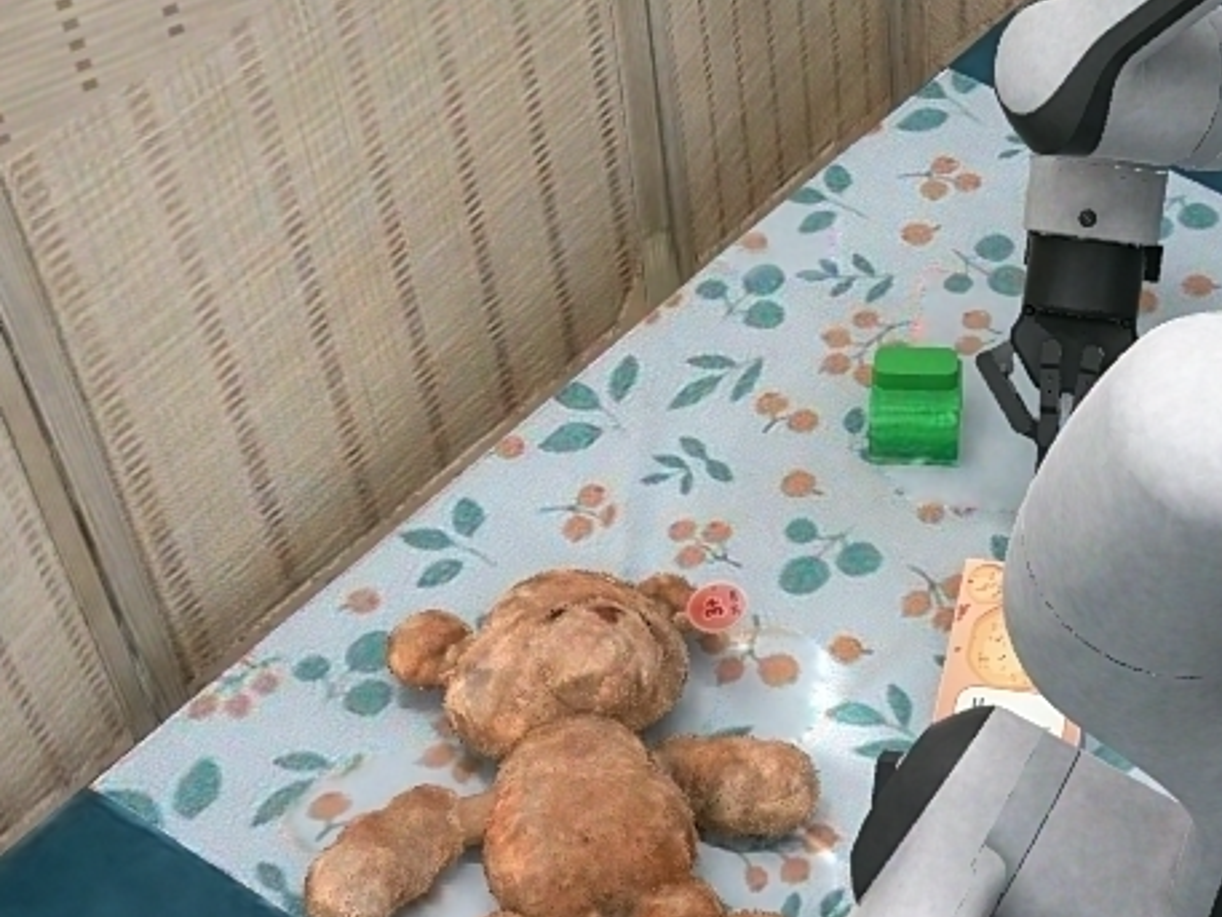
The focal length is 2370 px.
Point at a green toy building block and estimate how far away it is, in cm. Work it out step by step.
Location: (929, 391)
Opposite edges: (913, 464), (917, 347)
Apparent size = sqrt((917 - 913)^2 + (464 - 347)^2) = 117 px
Actual size: about 8.3 cm
Distance = focal length * actual size / apparent size = 2370 * 8.3 / 117 = 168.1 cm
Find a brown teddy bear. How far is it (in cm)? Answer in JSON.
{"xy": [594, 902], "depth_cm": 138.1}
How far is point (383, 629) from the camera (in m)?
1.60
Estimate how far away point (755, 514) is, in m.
1.66
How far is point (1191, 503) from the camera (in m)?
0.79
